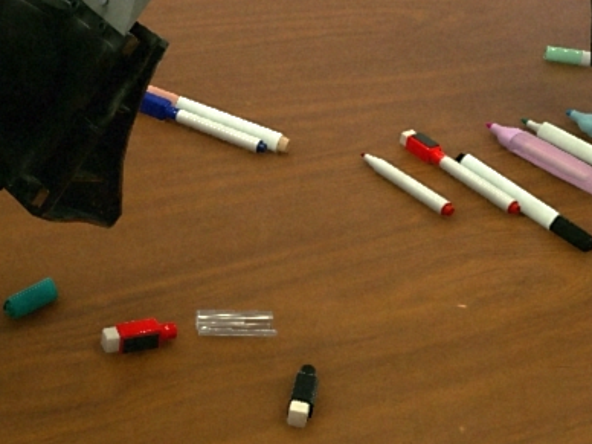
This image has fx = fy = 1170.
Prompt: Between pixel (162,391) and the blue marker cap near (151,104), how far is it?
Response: Around 30 cm

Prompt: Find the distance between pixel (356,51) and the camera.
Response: Around 101 cm

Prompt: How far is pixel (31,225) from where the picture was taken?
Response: Around 71 cm

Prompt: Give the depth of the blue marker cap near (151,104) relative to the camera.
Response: Around 85 cm

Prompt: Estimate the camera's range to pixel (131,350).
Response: Around 62 cm

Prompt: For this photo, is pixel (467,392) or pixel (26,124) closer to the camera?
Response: Pixel (26,124)

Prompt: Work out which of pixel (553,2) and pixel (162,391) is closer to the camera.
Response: Pixel (162,391)

